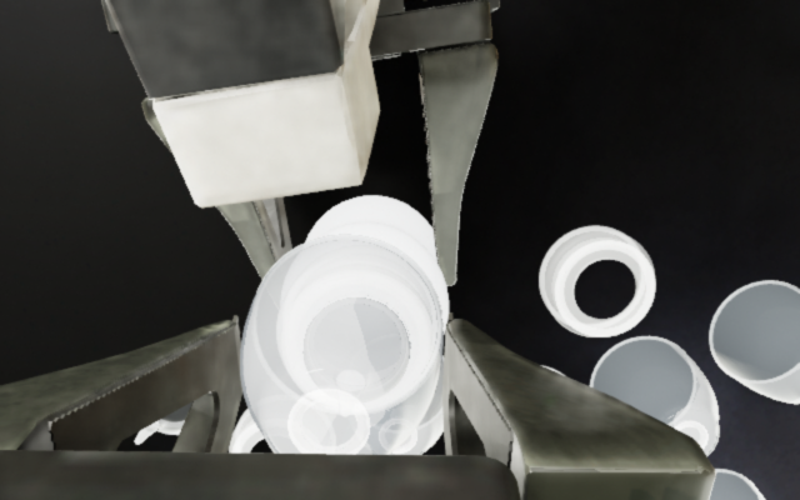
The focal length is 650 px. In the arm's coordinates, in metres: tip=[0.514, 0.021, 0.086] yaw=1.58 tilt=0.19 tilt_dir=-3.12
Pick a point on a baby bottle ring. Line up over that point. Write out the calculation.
Baby bottle ring: pixel (598, 243)
Where the gripper would land: (345, 335)
Offset right in the image ≈ 0.087 m
Offset up in the image ≈ 0.001 m
Image right, in the arm's axes = (cos(yaw), sin(yaw)) = (cos(1.58), sin(1.58)) = (-0.009, 1.000)
Image up, in the arm's axes = (-sin(yaw), cos(yaw)) = (-1.000, -0.009)
Move = offset right * image right + offset up * image up = 0.087 * (-0.009, 1.000) + 0.001 * (-1.000, -0.009) = (-0.002, 0.087) m
Target = tip + move = (0.514, 0.021) + (-0.002, 0.087) = (0.512, 0.108) m
Length of the move = sqrt((-0.002)^2 + 0.087^2) = 0.087 m
Lined up before the move (within 0.02 m)? 0.087 >= 0.02, so no
